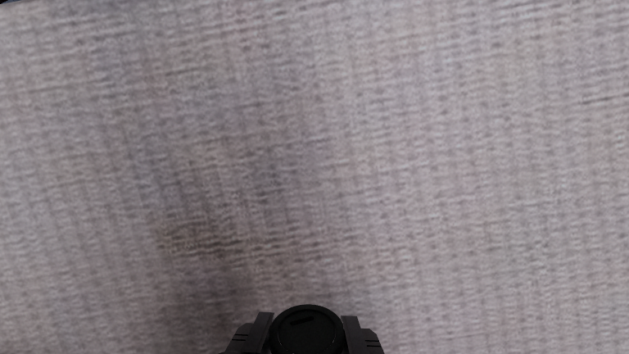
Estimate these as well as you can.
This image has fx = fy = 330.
need distance the surface at x=482, y=295 to the surface at x=304, y=191
(in mm) 129 mm
Tell me the distance from the viewpoint to the surface at x=304, y=237. (in mm) 199 mm
Distance, the surface at x=91, y=311 to the surface at x=5, y=311 in mm? 54 mm
Can you tell how far the surface at x=5, y=311 is from the camera in mm? 207 mm
Camera distance of the surface at x=482, y=295 in mm? 205 mm
What's the distance between the surface at x=179, y=162 and the surface at x=230, y=165 in mm? 30 mm
From where this photo was taken, how far away is the surface at x=179, y=162 in mm? 193 mm
What distance is the surface at x=230, y=165 from the camera at in mm? 193 mm
